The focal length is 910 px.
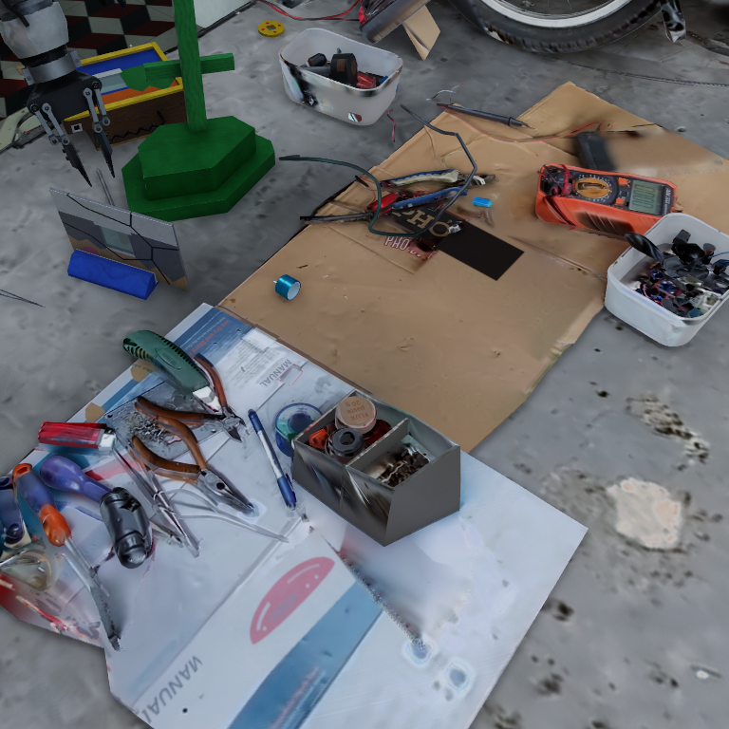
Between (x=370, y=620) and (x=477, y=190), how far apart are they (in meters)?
0.654

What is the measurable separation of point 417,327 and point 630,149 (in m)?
0.491

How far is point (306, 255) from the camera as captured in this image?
3.861ft

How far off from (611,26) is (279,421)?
869 millimetres

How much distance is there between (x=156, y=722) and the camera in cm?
79.7

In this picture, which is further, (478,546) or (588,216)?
(588,216)

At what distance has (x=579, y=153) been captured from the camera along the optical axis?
1.336 meters

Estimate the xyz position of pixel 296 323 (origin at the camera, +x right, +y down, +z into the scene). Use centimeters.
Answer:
(-8.2, -5.0, 110.3)

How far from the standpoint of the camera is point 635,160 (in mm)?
1330

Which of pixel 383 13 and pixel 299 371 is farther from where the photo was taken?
pixel 383 13

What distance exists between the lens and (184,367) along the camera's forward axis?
3.379ft

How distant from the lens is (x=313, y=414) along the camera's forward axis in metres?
0.979

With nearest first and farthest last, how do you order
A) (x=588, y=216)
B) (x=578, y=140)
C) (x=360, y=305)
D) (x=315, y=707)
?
(x=315, y=707) < (x=360, y=305) < (x=588, y=216) < (x=578, y=140)

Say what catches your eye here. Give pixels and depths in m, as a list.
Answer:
- thin rectangular panel (132, 247): 1.095 m
- green stand (195, 149): 1.212 m
- divided box (373, 505): 0.871 m
- green utility knife (151, 341): 1.049 m
- orange digital multimeter (637, 207): 1.189 m

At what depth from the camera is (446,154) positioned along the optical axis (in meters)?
1.322

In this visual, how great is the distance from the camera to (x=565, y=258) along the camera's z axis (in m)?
1.193

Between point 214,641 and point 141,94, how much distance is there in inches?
31.62

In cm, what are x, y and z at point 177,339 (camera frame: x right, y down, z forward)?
(-22.1, -3.0, 107.6)
